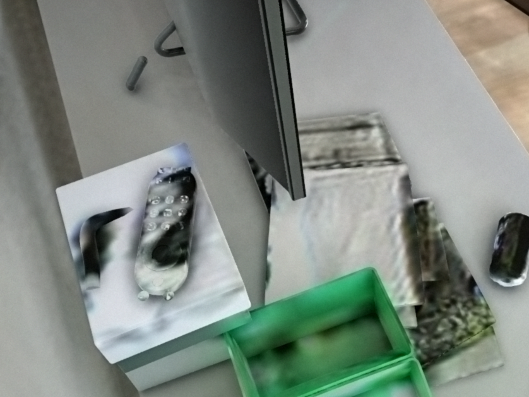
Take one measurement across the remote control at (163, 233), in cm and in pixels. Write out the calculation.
Physical size ≈ 3.9 cm
Endpoints: (141, 230), (191, 237)
Apparent size = √((191 − 141)² + (237 − 230)²) = 50 px
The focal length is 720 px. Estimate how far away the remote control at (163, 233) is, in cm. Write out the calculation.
Distance = focal length × physical size / apparent size = 720 × 3.9 / 50 = 56.2 cm
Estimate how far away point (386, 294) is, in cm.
58.3
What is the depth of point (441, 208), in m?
0.741
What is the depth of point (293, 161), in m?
0.639
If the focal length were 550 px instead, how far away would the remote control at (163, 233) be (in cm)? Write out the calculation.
Distance = focal length × physical size / apparent size = 550 × 3.9 / 50 = 42.9 cm
